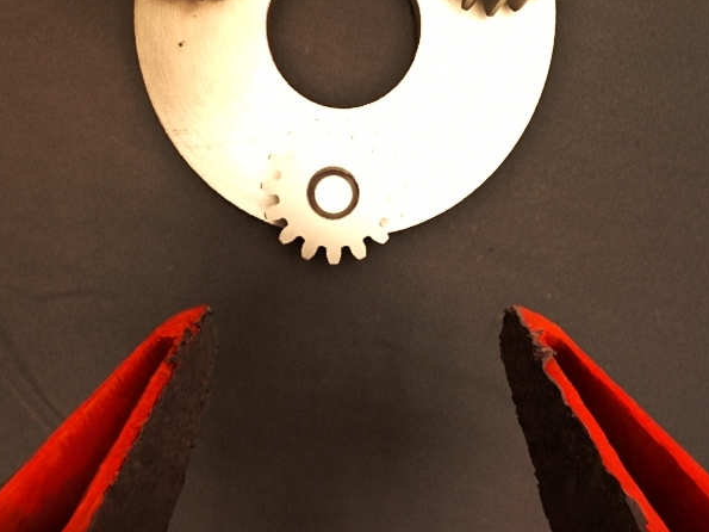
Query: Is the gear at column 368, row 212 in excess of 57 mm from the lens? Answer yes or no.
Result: yes
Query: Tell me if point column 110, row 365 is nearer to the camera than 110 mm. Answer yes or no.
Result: no
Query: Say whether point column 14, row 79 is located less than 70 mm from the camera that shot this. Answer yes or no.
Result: no
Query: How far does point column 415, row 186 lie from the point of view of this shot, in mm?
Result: about 157 mm
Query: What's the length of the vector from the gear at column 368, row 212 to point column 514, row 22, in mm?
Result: about 81 mm
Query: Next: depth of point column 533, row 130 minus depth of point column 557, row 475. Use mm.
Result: about 92 mm
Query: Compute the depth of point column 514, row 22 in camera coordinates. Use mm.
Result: about 148 mm
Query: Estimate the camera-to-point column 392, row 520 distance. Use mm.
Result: about 186 mm
